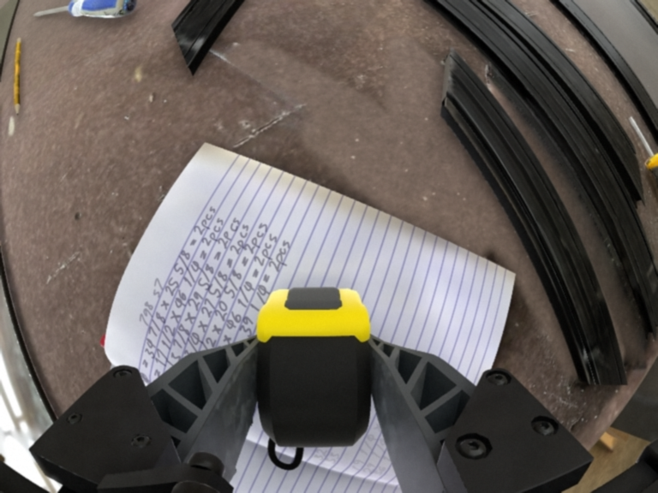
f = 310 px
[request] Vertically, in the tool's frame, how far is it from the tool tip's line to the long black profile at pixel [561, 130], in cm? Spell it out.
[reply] Twelve centimetres up.
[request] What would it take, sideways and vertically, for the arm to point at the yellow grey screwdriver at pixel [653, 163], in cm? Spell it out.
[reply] Thirty-four centimetres right, then twelve centimetres up.
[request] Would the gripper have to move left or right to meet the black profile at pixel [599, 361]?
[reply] Right.
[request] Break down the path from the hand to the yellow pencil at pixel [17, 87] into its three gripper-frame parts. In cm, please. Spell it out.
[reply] Thirty-four centimetres left, then twenty-one centimetres up, then eleven centimetres forward.
